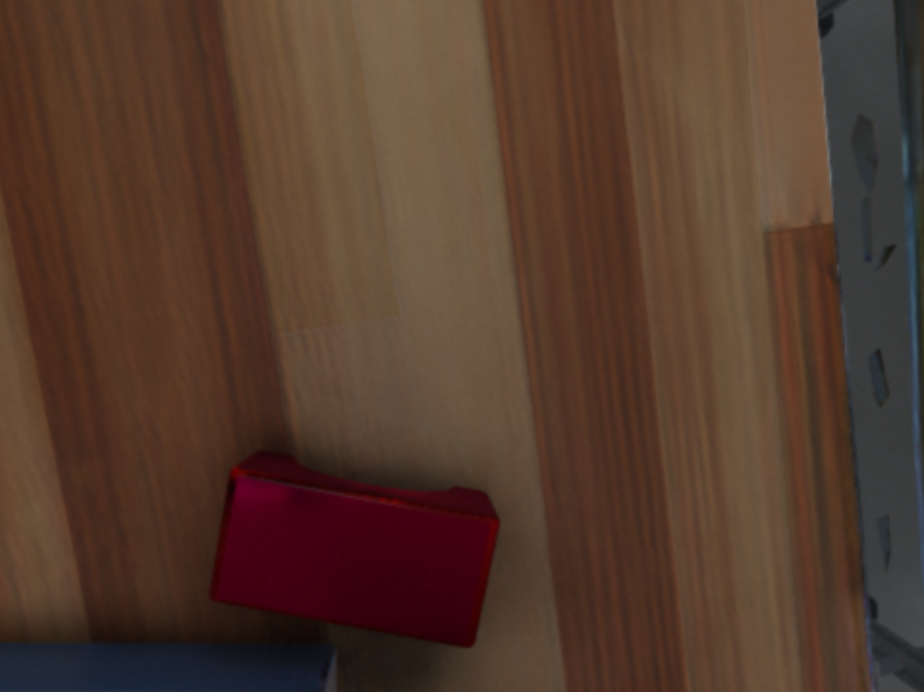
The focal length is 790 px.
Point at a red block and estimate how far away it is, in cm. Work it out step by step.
Pixel: (267, 554)
Opposite edges: (220, 522), (489, 572)
Size in the image = √((489 - 220)² + (572 - 522)²) = 274 px
True size ≈ 5.9 cm
Distance = focal length · true size / size in the image = 790 · 5.9 / 274 = 17.0 cm
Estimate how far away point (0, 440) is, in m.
0.197
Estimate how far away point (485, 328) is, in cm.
19.4
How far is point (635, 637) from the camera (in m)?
0.204
